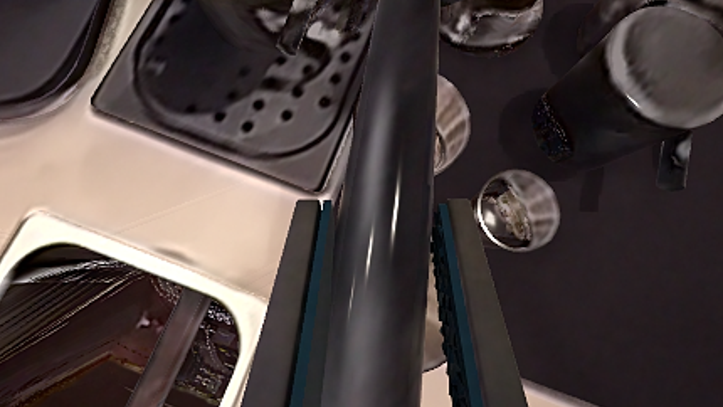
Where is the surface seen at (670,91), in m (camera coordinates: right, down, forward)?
(0.150, -0.055, 0.171)

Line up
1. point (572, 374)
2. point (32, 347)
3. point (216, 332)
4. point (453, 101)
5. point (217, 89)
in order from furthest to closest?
point (216, 332)
point (32, 347)
point (217, 89)
point (572, 374)
point (453, 101)

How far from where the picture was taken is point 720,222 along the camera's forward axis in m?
0.251

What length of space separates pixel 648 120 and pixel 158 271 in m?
0.288

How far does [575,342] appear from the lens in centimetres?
23.9

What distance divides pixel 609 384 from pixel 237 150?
280 millimetres

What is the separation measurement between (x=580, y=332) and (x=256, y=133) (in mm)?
249

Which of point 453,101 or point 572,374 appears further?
point 572,374

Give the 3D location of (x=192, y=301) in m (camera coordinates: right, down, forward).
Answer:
(-0.111, 0.063, 0.265)

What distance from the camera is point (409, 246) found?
0.093 metres

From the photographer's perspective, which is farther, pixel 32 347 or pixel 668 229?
pixel 32 347

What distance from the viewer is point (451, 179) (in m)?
0.256

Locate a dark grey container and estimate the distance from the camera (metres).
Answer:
(604, 101), 0.186 metres

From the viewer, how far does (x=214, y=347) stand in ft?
1.272

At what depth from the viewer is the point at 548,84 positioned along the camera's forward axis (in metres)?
0.267

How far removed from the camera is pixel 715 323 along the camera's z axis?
0.240 m

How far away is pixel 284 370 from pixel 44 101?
29.2 centimetres

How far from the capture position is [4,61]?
0.888ft
